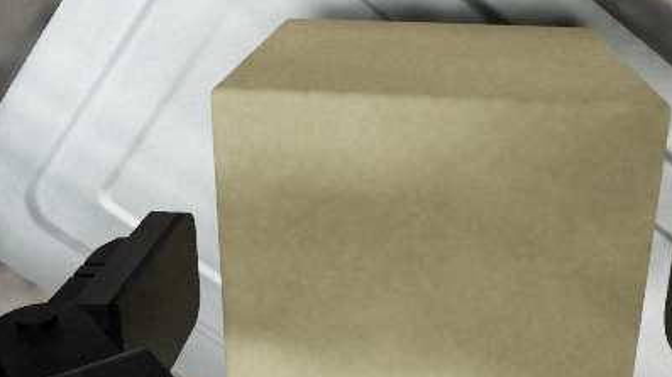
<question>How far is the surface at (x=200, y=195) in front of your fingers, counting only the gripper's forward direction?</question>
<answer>Approx. 4.9 centimeters.</answer>
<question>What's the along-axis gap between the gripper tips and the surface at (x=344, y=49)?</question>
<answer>Approx. 1.2 centimeters.</answer>
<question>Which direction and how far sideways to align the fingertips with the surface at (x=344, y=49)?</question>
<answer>Left 1.7 centimeters.</answer>
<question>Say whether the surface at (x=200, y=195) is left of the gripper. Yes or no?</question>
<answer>Yes.</answer>
